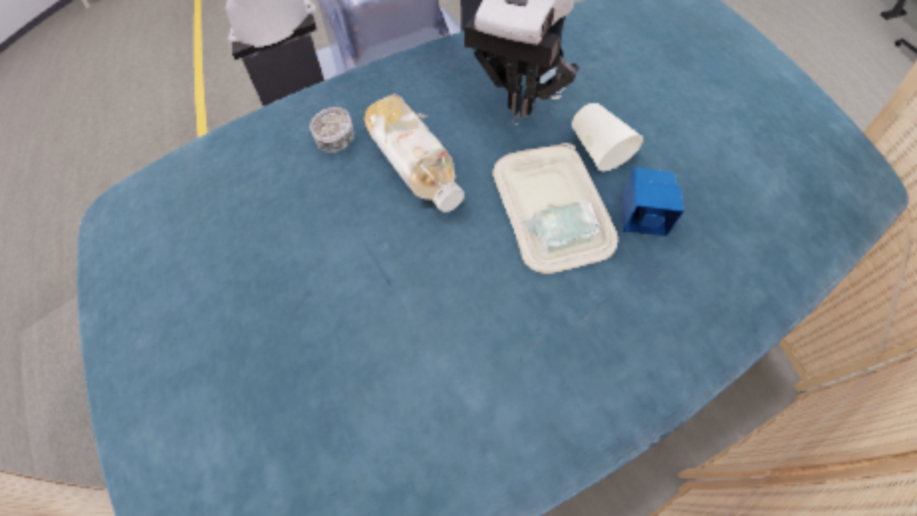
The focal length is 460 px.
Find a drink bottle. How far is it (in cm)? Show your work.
Pixel: (423, 179)
Endpoints: (391, 161), (430, 132)
Size in pixels = √((430 - 391)² + (161 - 132)²) = 49 px
Actual size ≈ 6.2 cm
Depth = focal length · actual size / size in pixels = 460 · 6.2 / 49 = 58.2 cm
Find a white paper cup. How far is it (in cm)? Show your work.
Pixel: (594, 133)
Endpoints: (578, 111), (627, 159)
Size in pixels = √((627 - 578)² + (159 - 111)²) = 69 px
Actual size ≈ 9.7 cm
Depth = focal length · actual size / size in pixels = 460 · 9.7 / 69 = 64.7 cm
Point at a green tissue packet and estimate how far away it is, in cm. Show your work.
Pixel: (578, 225)
Endpoints: (536, 234), (595, 218)
Size in pixels = √((595 - 536)² + (234 - 218)²) = 61 px
Actual size ≈ 7.7 cm
Depth = focal length · actual size / size in pixels = 460 · 7.7 / 61 = 58.1 cm
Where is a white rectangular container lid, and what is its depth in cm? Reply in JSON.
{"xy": [523, 197], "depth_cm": 59.8}
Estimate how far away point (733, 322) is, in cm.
52.8
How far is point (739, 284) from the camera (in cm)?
55.3
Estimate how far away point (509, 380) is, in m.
0.49
